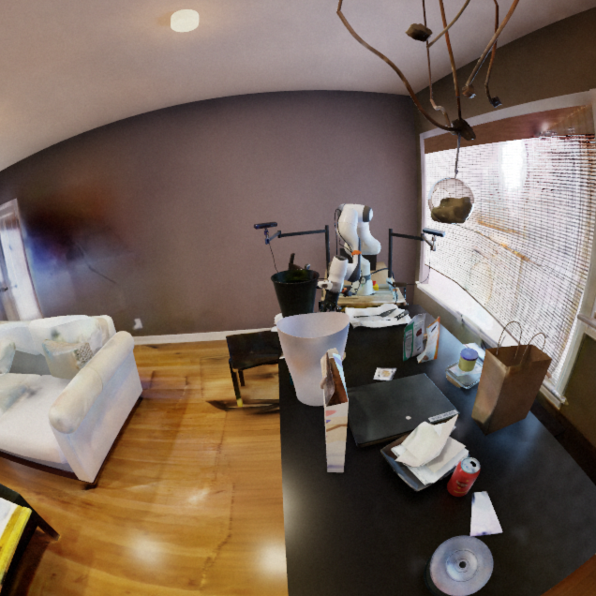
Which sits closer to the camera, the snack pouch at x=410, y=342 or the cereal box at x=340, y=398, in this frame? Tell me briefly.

The cereal box, it seems.

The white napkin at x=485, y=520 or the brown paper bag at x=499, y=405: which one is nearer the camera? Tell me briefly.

Closer: the white napkin

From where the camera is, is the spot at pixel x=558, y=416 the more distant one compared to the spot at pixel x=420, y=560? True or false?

true

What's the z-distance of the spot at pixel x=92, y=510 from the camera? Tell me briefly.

Somewhere near 1154 millimeters.

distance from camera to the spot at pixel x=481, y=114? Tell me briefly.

The camera is 1522 millimeters from the spot at pixel x=481, y=114.

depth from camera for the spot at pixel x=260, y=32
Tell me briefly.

It's about 1241 millimeters away.

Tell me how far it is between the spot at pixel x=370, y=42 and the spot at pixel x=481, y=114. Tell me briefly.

Estimated: 899 millimeters.

